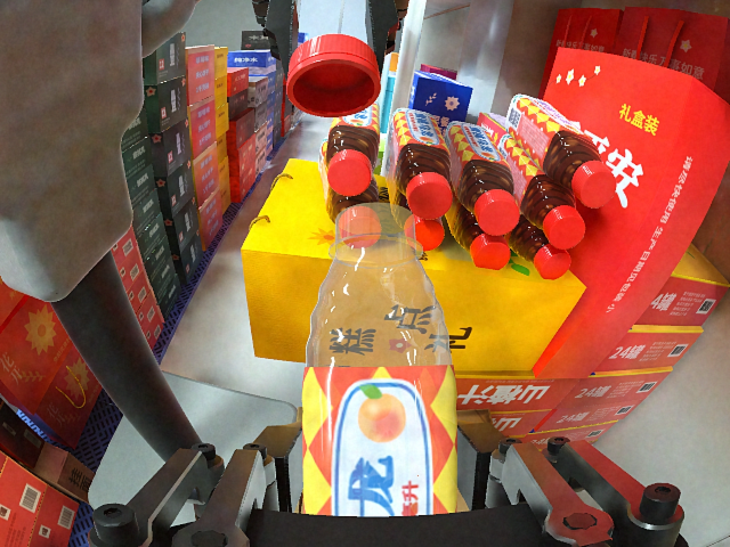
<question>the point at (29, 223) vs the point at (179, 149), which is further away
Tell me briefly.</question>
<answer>The point at (179, 149) is the more distant one.</answer>
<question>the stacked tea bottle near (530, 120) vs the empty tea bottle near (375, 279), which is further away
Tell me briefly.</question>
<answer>The stacked tea bottle is the more distant one.</answer>
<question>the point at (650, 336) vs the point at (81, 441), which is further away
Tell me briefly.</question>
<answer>The point at (81, 441) is the more distant one.</answer>
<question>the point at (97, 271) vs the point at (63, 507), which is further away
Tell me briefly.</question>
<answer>The point at (63, 507) is the more distant one.</answer>
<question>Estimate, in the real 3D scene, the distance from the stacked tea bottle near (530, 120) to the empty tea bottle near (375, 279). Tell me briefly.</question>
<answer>Around 32.0 centimetres, point to point.</answer>
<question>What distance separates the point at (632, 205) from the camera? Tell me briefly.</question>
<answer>Roughly 26.6 centimetres from the viewpoint.</answer>
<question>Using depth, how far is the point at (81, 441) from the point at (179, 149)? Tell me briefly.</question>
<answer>135.9 centimetres</answer>
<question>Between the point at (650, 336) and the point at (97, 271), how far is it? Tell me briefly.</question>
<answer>Best guess: 81.3 centimetres.</answer>
